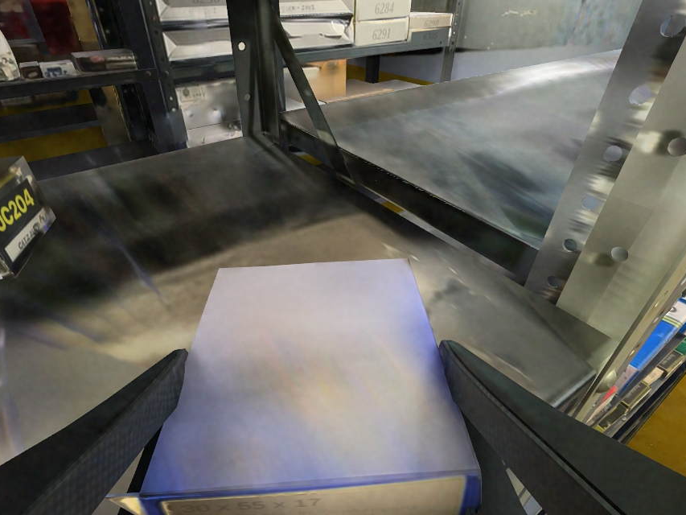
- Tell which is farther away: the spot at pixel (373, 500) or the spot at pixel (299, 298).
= spot at pixel (299, 298)
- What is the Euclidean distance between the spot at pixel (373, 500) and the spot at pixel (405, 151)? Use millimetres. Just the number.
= 330
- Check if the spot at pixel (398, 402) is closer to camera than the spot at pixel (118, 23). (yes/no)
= yes
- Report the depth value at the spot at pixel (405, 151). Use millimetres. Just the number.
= 366
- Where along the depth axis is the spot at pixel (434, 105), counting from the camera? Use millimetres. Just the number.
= 505
